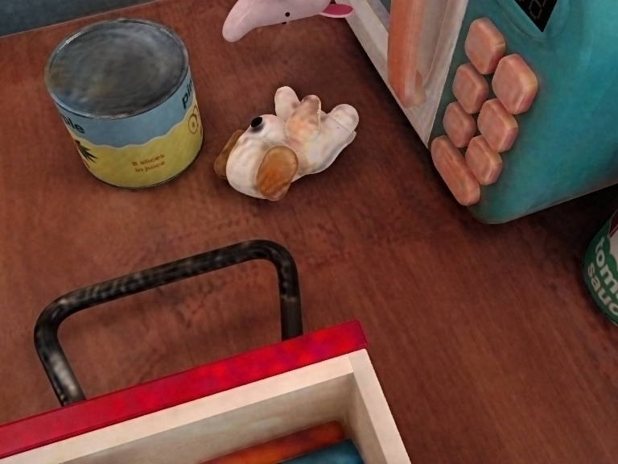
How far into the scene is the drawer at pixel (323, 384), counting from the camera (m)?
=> about 0.167 m
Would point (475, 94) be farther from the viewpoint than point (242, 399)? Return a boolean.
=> true
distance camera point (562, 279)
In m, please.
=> about 0.277 m
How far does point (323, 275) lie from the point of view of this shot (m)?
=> about 0.277 m
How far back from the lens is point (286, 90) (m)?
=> about 0.304 m
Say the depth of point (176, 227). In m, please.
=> about 0.290 m
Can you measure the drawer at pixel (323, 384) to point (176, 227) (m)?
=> about 0.147 m
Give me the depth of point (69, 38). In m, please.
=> about 0.282 m
